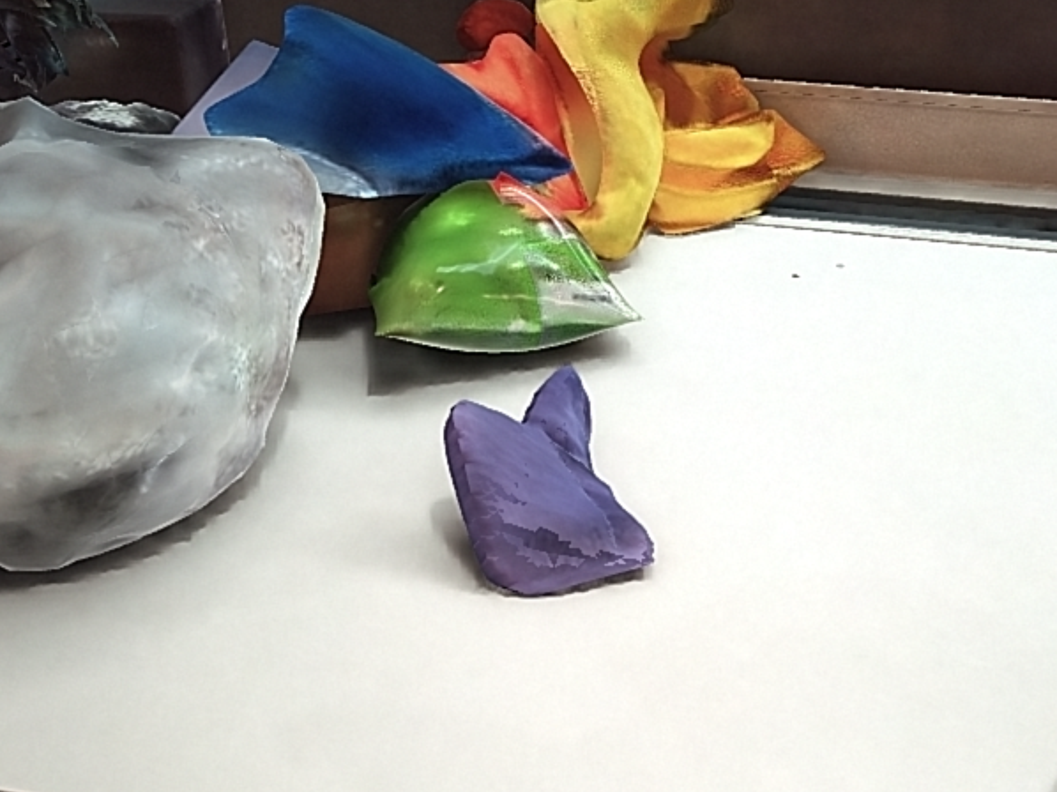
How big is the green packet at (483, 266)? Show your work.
Real size: about 11.8 cm
Edge pixels: (376, 266), (600, 266)
Apparent size = 600 - 376 = 224 px
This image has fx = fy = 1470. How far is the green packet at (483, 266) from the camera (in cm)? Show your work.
Distance = focal length * real size / apparent size = 1470 * 11.8 / 224 = 77.4 cm
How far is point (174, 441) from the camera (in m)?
0.575
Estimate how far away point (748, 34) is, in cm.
97.8
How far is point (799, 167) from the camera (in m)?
0.931
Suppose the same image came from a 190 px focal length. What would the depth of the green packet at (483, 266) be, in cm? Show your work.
Distance = focal length * real size / apparent size = 190 * 11.8 / 224 = 10.0 cm
